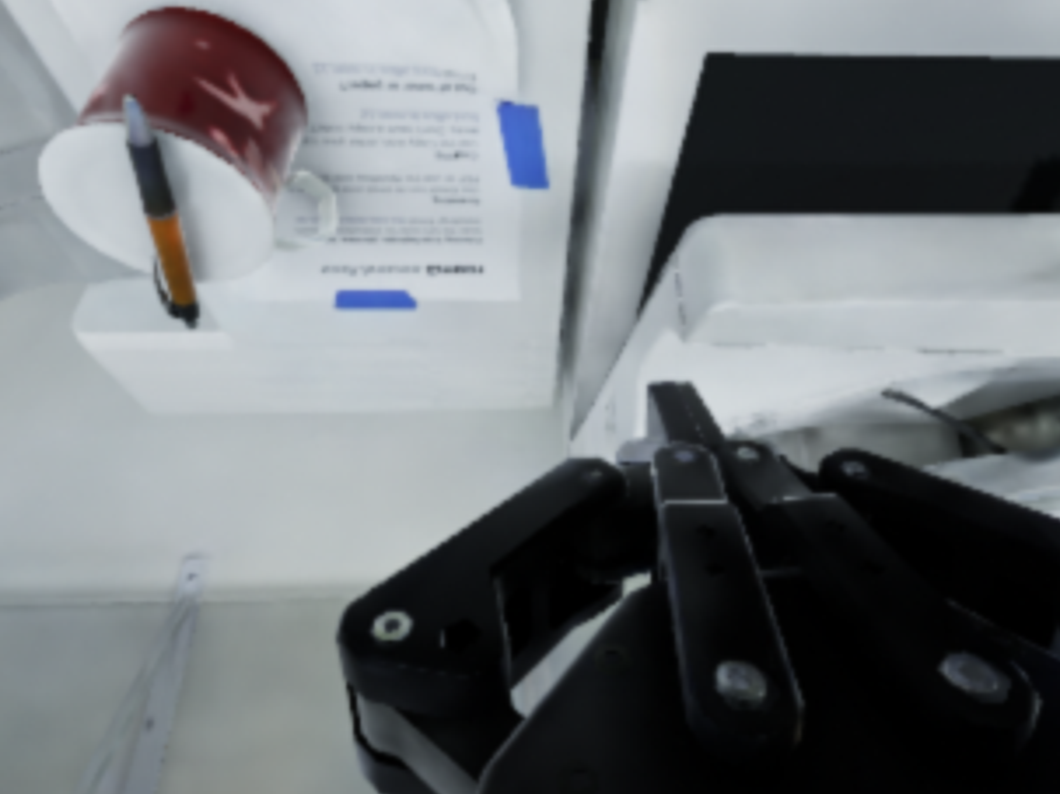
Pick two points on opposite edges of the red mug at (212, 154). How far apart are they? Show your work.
True span ≈ 12.6 cm
Opposite edges: (139, 269), (279, 49)
Span in pixels = √((279 − 139)² + (269 − 49)²) = 261 px
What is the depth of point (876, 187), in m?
0.384
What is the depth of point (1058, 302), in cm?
20.0
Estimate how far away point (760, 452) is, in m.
0.124
